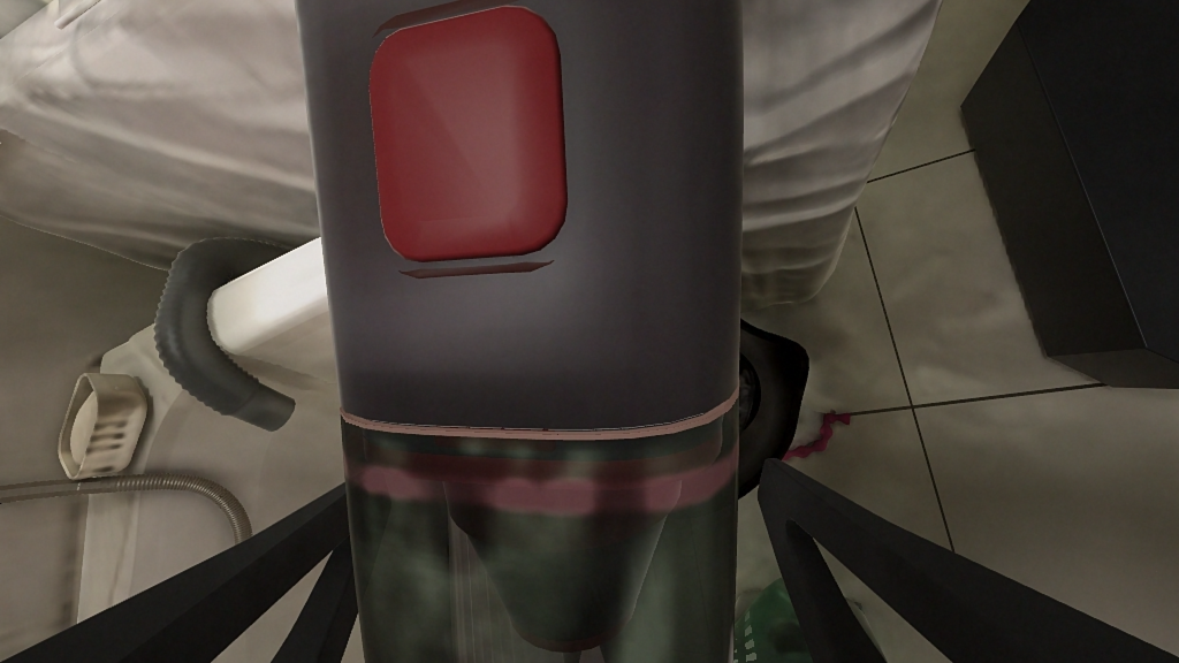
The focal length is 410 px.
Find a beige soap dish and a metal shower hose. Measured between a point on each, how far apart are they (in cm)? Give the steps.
Beige soap dish: at (119, 425), depth ~ 32.0 cm
Metal shower hose: at (50, 486), depth ~ 31.0 cm
Gap across the image ~ 6.0 cm
Depth gap = 32.0 - 31.0 = 1.0 cm
Distance = sqrt(gap across the image**2 + depth gap**2) = sqrt(6.0**2 + 1.0**2) = 6.1 cm
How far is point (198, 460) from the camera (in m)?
0.37
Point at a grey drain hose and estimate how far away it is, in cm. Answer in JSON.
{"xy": [265, 409], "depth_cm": 31.4}
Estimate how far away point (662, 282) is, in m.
0.06
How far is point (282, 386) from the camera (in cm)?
37.0
